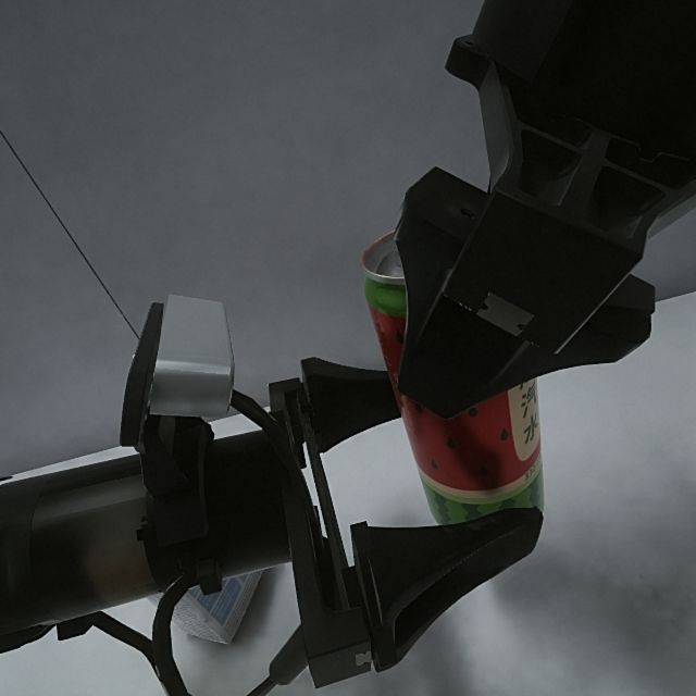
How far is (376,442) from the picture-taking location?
392mm

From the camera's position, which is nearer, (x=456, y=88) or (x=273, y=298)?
(x=456, y=88)

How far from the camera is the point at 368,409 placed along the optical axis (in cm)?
23.3

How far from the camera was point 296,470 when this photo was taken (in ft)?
0.494

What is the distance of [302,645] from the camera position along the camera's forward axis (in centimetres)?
17.0

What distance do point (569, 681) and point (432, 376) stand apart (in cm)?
20.8

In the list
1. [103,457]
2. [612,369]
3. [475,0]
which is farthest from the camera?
[103,457]

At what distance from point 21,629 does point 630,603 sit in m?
0.295

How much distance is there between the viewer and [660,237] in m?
0.402

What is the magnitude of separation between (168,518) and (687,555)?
0.955 ft

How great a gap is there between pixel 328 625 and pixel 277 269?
1.053 ft

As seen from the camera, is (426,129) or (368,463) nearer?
(426,129)

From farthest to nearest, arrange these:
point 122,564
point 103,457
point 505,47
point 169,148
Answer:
point 103,457
point 169,148
point 122,564
point 505,47

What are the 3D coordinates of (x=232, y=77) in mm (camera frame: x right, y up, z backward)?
(-87, 204, -313)

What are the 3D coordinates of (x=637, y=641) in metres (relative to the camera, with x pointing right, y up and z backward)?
(0.155, -0.157, -0.222)

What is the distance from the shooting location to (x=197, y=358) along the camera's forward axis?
124 millimetres

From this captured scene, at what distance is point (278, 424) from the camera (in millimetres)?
158

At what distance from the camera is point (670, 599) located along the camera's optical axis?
23.2 cm

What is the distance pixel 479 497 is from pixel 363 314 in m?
0.278

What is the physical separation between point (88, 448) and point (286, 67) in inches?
18.69

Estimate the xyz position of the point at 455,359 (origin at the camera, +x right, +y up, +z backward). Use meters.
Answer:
(0.031, -0.003, -0.119)

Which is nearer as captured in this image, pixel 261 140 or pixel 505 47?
pixel 505 47

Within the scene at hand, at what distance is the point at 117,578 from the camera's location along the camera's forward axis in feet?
0.484
